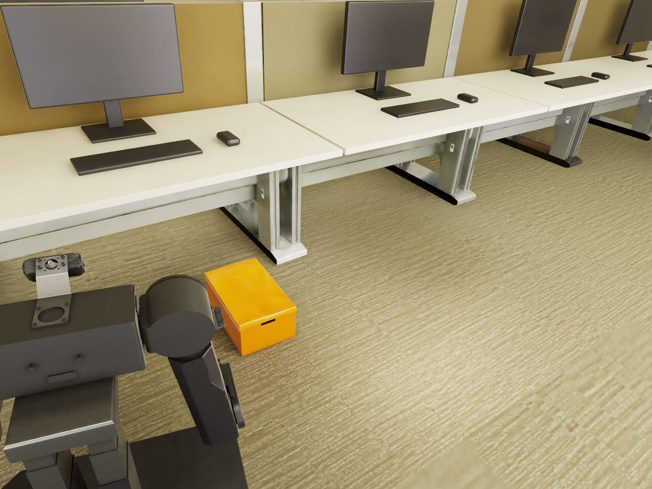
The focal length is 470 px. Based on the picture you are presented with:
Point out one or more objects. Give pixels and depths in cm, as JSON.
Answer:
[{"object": "orange box lid", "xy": [247, 306], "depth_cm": 191.9}]

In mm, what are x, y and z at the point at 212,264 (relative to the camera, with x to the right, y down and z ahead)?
(-590, 102, 2427)

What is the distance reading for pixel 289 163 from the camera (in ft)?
5.61

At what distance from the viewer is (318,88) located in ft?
8.19

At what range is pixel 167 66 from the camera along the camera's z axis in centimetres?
184.3

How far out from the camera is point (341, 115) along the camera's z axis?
7.191 ft

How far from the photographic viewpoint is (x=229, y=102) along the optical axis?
224.9 cm

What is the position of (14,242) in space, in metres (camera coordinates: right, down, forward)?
(-1.239, -0.007, 1.863)

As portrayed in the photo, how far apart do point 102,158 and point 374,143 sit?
3.324 ft

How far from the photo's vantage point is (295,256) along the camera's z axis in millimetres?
2485

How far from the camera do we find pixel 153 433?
158.8 centimetres

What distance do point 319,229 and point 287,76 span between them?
882mm

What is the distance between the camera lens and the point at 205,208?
2.29m

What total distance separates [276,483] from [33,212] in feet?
3.54

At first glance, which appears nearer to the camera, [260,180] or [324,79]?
[260,180]

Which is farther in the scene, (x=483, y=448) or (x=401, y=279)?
(x=401, y=279)

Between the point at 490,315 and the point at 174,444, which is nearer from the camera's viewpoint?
the point at 174,444

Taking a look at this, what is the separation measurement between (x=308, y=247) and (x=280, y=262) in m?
0.23
